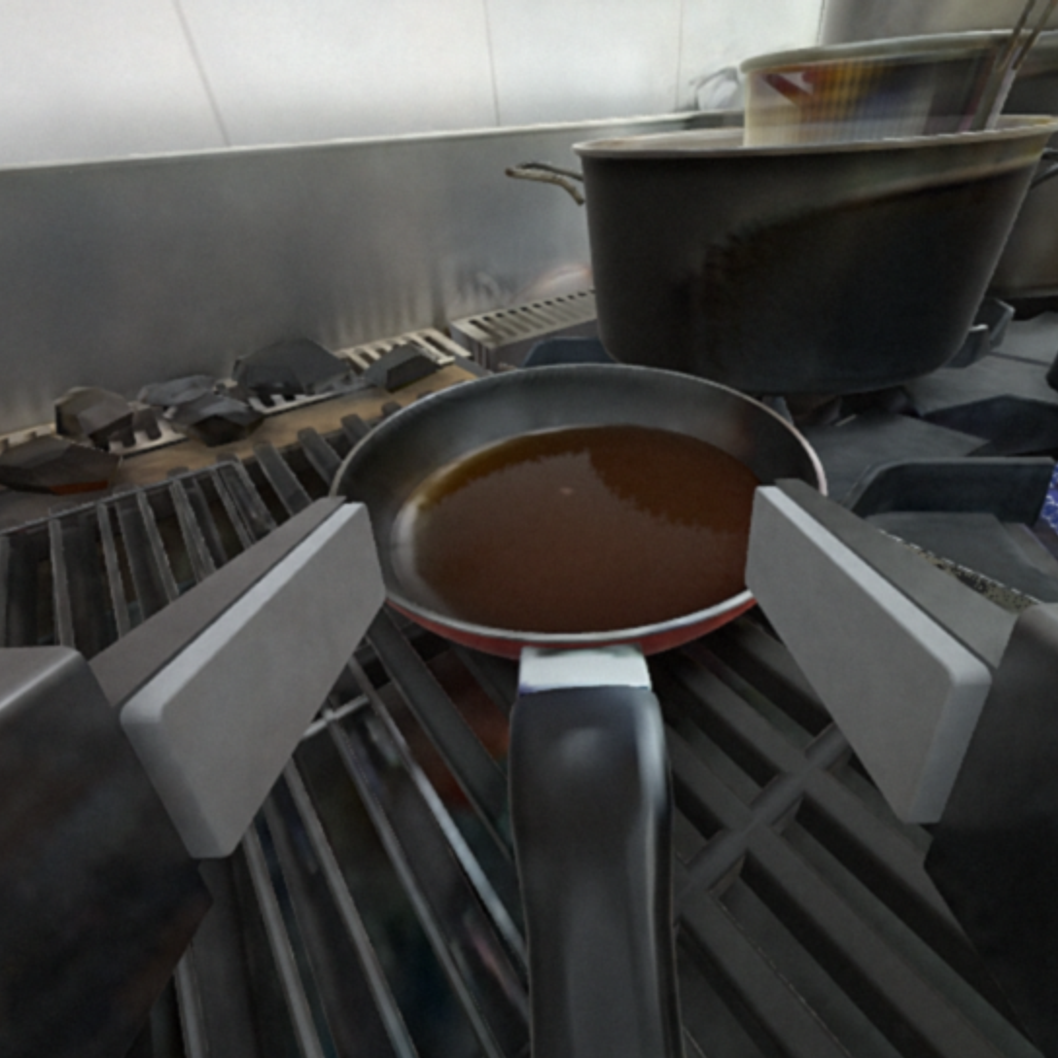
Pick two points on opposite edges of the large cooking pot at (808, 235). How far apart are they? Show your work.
True size ≈ 12.4 cm
Opposite edges: (804, 144), (815, 396)
Apparent size = √((815 - 804)² + (396 - 144)²) = 252 px
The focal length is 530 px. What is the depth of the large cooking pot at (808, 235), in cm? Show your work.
Distance from the camera = focal length × true size / apparent size = 530 × 12.4 / 252 = 26.1 cm
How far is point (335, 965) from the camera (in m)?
0.121
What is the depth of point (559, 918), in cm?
8.1
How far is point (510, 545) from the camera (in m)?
0.208
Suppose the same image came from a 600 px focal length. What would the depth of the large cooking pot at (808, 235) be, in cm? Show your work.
Distance from the camera = focal length × true size / apparent size = 600 × 12.4 / 252 = 29.5 cm
